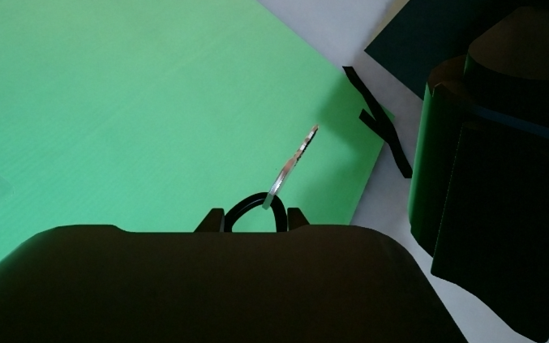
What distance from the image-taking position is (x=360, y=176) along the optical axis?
0.385m

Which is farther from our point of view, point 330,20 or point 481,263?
point 330,20

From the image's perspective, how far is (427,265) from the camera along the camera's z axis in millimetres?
374

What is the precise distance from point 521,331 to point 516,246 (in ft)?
0.101

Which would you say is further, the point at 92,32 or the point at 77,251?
the point at 92,32

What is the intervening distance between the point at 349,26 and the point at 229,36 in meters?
0.187

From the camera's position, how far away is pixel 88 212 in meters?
0.250

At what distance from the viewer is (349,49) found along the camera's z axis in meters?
0.497

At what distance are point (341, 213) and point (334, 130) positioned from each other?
0.277 feet

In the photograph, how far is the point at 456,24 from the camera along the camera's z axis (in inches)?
9.80

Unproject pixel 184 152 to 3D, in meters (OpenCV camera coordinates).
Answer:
(-0.060, -0.013, 0.305)

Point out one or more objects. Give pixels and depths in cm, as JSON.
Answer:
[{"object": "key", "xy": [260, 198], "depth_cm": 16.2}]

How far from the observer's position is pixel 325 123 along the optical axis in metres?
0.399

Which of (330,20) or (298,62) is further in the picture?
(330,20)

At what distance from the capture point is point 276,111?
1.228ft

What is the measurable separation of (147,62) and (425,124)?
0.773 ft

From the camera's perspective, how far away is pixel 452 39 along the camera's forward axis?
0.835 ft

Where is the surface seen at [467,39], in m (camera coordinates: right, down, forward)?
(0.107, -0.074, 0.251)
